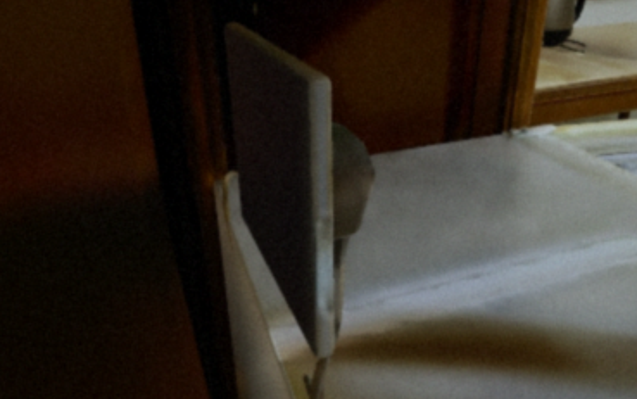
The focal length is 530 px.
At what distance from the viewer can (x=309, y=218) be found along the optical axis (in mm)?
165

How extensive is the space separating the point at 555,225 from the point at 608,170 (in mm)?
161

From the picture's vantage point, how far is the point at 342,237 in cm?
20.8

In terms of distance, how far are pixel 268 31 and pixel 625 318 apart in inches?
19.15

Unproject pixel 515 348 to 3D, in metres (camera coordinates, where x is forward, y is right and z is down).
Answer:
(0.364, 0.132, 0.100)

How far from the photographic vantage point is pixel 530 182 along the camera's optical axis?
589mm

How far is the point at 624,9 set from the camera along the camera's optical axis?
68.33 inches

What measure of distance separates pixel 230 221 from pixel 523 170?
0.34 metres

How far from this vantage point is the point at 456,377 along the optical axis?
0.34 metres

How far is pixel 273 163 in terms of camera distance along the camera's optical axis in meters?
0.20

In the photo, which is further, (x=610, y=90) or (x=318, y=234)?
(x=610, y=90)

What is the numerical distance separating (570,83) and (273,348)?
0.97m

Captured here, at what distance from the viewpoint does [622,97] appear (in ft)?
3.89

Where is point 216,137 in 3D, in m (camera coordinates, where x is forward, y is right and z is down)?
(0.612, -0.117, -0.072)

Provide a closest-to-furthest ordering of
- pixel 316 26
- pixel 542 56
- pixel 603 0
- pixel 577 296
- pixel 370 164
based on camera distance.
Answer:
pixel 370 164, pixel 577 296, pixel 316 26, pixel 542 56, pixel 603 0

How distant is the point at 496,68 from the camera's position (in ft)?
2.60

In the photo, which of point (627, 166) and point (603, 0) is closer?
point (627, 166)
